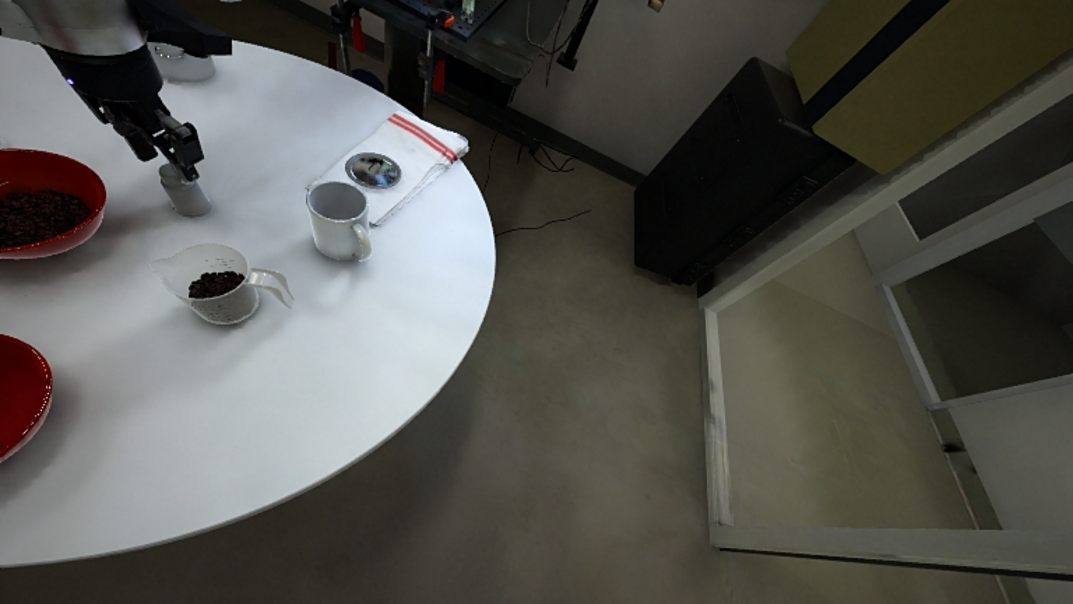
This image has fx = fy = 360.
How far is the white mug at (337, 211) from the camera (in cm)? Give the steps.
Real span ≈ 12.3 cm
Opposite edges: (336, 180), (341, 259)
Span in the image = sqrt((341 - 336)^2 + (259 - 180)^2) = 79 px
Depth = focal length * real span / span in the image = 360 * 12.3 / 79 = 56.1 cm
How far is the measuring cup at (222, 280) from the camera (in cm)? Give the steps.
Real span ≈ 9.7 cm
Opposite edges: (202, 318), (239, 251)
Span in the image = sqrt((239 - 202)^2 + (318 - 251)^2) = 77 px
Depth = focal length * real span / span in the image = 360 * 9.7 / 77 = 45.4 cm
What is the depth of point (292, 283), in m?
0.55
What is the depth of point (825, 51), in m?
1.32
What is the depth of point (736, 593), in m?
1.29
